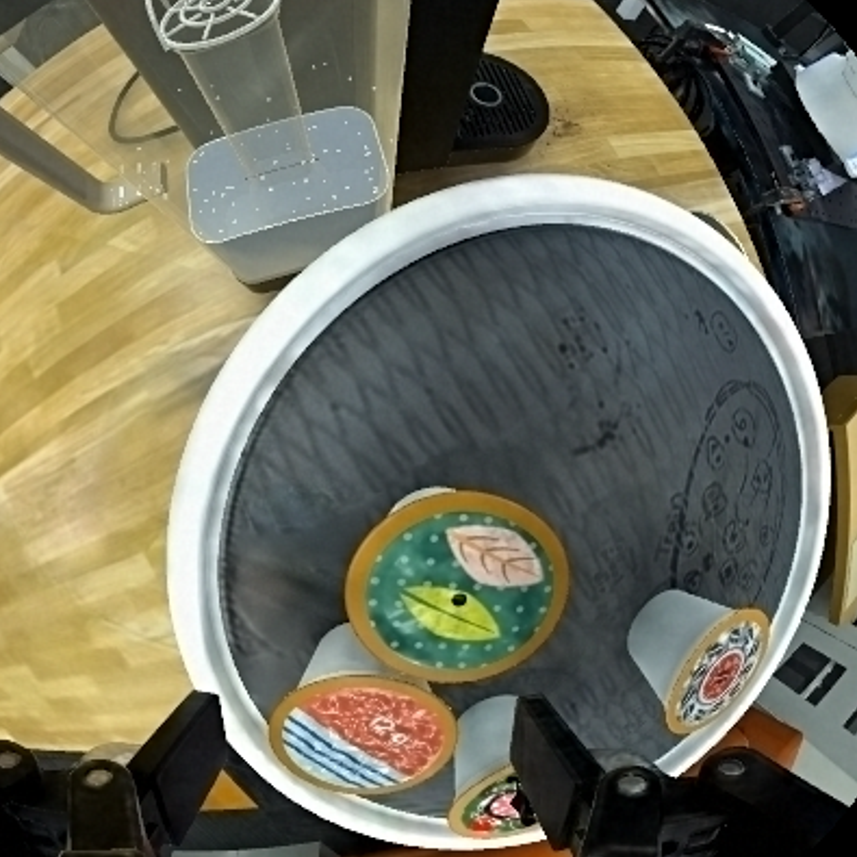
Of pixel (552, 335) and pixel (287, 515), the fingertips are closer to pixel (287, 515).
From the hand's current position, pixel (142, 474) is to the left.
The approach-axis offset between the TCP and pixel (142, 474) is nine inches.
